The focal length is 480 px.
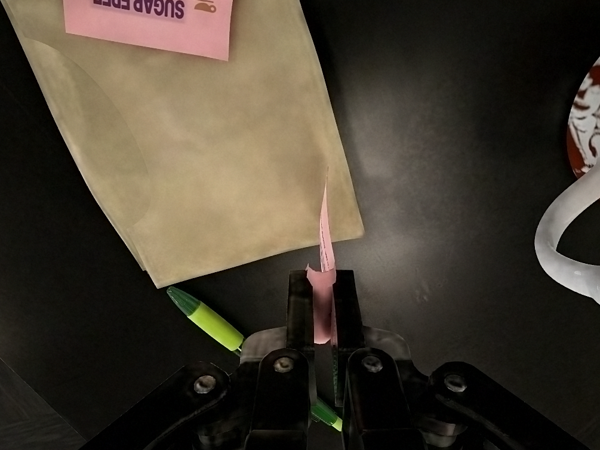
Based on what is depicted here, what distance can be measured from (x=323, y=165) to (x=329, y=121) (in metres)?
0.020

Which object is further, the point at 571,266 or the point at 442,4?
the point at 442,4

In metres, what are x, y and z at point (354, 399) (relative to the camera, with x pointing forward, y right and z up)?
(0.106, 0.012, -0.038)

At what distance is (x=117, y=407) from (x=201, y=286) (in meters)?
0.106

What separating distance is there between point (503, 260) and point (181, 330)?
17.3cm

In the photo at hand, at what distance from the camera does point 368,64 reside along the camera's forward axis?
0.199 m

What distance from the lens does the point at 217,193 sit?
0.716ft

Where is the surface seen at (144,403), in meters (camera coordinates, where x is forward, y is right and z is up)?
(0.104, -0.033, -0.039)

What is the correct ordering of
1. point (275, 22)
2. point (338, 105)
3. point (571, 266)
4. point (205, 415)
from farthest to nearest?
point (338, 105) > point (275, 22) > point (571, 266) > point (205, 415)

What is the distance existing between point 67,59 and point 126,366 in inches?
6.64

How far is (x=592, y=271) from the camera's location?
5.91 inches

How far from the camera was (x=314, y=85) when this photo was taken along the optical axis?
0.195m

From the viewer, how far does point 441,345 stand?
0.271 metres

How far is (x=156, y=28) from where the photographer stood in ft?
0.600

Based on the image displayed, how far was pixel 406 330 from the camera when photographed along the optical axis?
26.5cm

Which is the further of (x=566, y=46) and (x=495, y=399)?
(x=566, y=46)

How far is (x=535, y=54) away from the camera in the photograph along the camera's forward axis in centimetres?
19.7
